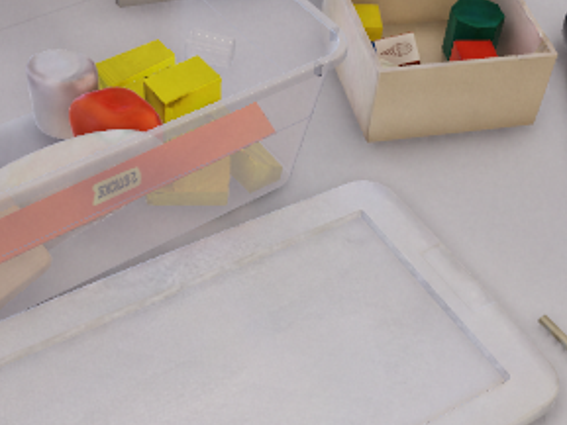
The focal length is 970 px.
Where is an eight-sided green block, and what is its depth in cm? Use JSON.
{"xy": [487, 18], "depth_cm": 72.7}
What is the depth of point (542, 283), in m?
0.628
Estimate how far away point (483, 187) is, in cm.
67.8
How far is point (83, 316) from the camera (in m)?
0.560
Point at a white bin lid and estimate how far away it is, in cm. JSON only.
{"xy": [277, 326], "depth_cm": 57.5}
